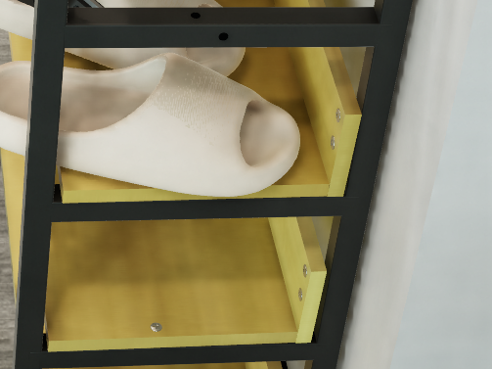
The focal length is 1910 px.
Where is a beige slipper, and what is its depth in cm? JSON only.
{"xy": [107, 127], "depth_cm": 160.5}
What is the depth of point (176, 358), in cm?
176.2
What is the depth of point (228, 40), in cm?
152.9
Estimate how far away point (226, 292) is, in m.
1.791
